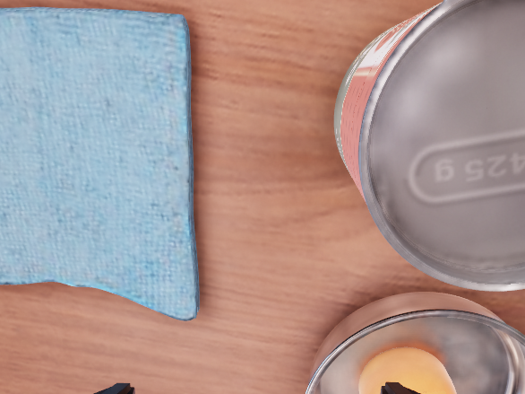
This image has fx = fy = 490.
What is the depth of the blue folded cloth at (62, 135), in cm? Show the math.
Physical span ~ 10.0 cm
Opposite edges: (62, 8), (62, 283)
Span in the image = 283 - 8 = 275 px
Distance from the camera = focal length * physical span / span in the image = 490 * 10.0 / 275 = 17.8 cm
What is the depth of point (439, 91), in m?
0.107
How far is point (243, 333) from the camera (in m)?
0.215
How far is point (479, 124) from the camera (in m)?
0.108
